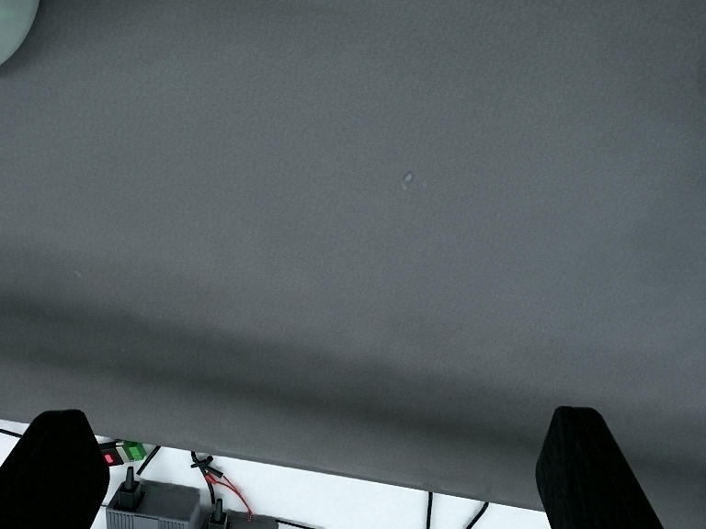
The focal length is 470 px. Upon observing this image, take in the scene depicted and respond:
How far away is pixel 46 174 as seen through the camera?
0.521 m

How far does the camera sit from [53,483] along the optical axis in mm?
73

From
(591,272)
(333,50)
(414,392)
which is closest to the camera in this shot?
(333,50)

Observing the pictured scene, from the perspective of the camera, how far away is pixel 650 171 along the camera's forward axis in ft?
1.612

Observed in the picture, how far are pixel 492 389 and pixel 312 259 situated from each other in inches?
11.41

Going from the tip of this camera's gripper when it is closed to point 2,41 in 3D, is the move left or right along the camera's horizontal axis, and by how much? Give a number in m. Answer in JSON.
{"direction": "left", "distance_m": 0.309}

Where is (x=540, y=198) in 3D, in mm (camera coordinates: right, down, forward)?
(203, -71, 508)

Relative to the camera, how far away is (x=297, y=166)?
1.659 ft

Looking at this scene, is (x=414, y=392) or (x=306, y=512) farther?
(x=306, y=512)

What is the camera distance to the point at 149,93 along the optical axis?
0.482 meters

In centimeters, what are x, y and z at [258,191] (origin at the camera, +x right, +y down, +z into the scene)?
(-10.4, -8.0, 51.8)

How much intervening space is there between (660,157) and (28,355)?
31.13 inches

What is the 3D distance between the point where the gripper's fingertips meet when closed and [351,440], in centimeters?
60.1

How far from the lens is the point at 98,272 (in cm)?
56.7

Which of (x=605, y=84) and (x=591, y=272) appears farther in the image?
(x=591, y=272)

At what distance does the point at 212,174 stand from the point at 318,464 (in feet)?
1.407

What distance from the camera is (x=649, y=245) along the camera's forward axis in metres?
0.523

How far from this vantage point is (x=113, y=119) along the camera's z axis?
0.495m

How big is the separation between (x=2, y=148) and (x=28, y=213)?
74 mm

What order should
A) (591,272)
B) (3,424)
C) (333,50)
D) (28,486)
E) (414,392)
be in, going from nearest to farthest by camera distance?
(28,486), (333,50), (591,272), (414,392), (3,424)

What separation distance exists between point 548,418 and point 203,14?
623 mm

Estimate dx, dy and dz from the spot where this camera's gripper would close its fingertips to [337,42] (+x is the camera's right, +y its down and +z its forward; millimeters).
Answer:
(-9, -240, 362)

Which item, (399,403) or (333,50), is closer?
(333,50)

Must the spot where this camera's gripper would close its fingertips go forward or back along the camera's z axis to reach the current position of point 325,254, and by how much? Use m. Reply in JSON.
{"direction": "forward", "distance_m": 0.451}

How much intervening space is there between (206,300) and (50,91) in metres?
0.275

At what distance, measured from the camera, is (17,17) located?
0.418 m

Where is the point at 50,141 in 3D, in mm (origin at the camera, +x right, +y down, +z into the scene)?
(-326, -132, 507)
